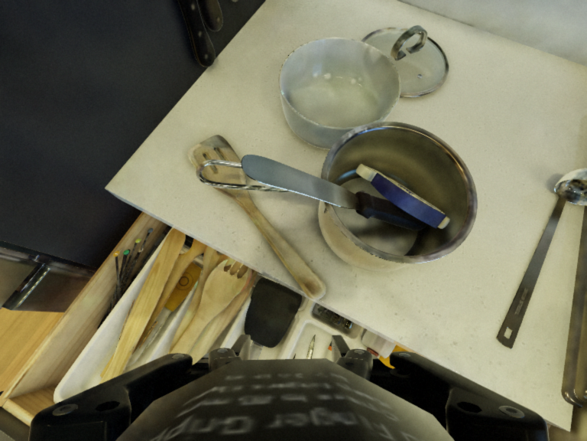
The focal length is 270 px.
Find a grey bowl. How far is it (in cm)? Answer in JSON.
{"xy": [314, 80], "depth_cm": 47.6}
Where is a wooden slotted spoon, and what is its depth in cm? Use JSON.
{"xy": [296, 262], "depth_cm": 35.9}
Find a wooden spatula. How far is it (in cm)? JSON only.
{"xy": [132, 326], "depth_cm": 45.0}
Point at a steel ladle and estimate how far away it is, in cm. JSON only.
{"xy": [574, 188], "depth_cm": 41.3}
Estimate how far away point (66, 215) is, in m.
0.365
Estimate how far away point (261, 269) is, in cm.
36.7
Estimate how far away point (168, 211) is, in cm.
39.1
